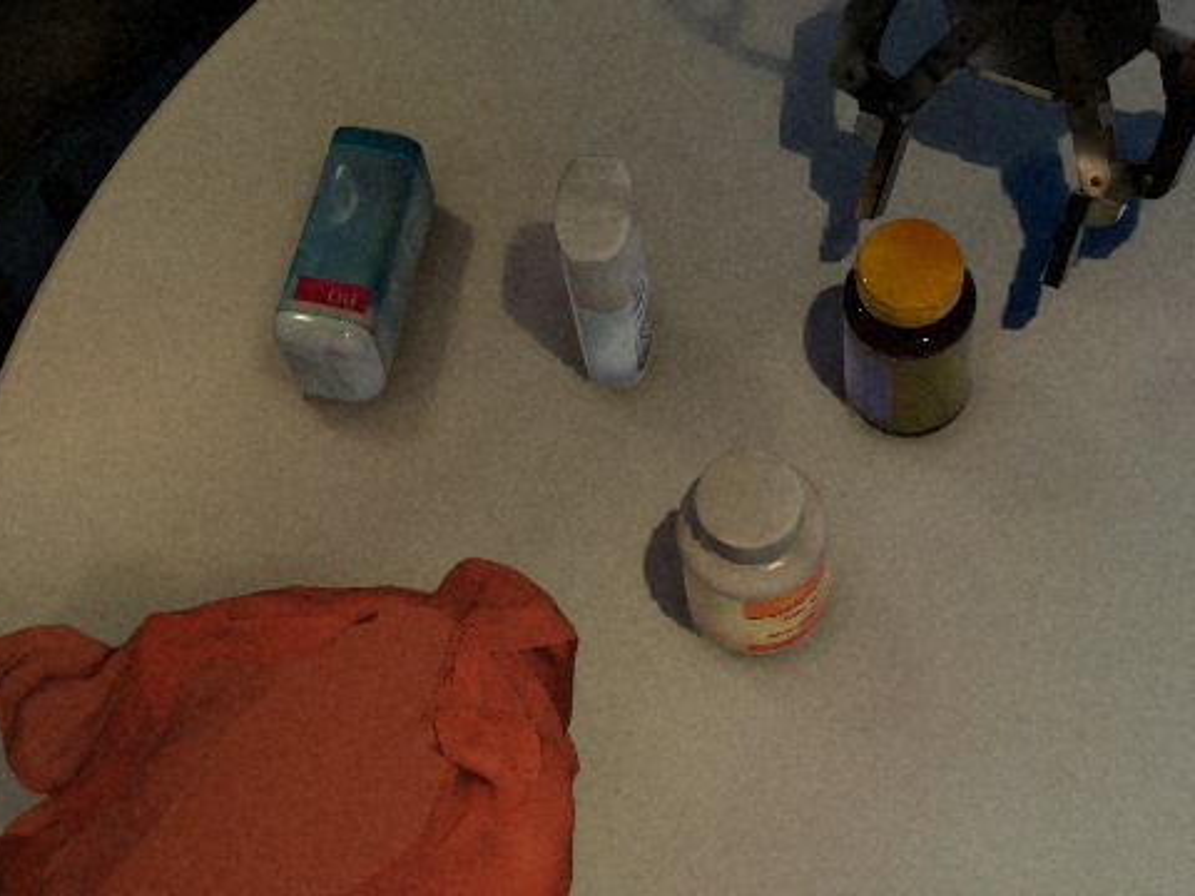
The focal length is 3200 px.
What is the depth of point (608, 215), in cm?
119.3
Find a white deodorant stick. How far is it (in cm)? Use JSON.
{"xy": [621, 364], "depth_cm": 127.1}
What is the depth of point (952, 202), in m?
1.31
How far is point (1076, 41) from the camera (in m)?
1.17
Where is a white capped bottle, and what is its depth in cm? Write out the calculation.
Pixel: (720, 586)
Edges: (684, 574), (828, 555)
Size in pixels = √((828 − 684)² + (574 − 555)²) = 145 px
Real size ≈ 5.5 cm
Distance from the camera = focal length × real size ÷ size in pixels = 3200 × 5.5 ÷ 145 = 121.4 cm
